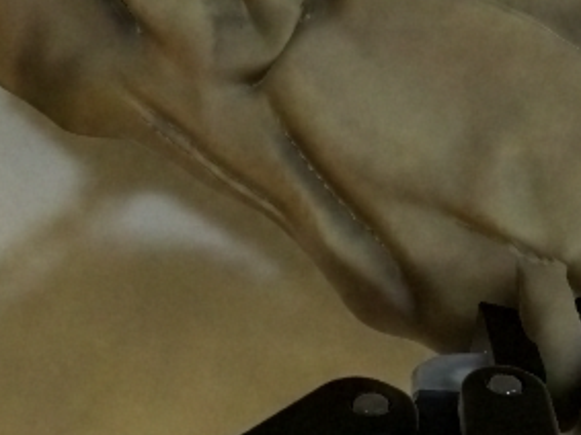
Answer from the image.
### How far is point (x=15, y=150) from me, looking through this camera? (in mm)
259 millimeters

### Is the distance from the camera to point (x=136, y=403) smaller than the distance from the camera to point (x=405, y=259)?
no

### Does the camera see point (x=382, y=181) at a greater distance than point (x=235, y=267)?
no

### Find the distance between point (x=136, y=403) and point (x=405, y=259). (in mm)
148 millimeters

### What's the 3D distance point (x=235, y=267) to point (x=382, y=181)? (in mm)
116 millimeters

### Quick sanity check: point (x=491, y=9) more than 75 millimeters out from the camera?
yes

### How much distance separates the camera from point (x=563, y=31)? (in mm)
164 millimeters

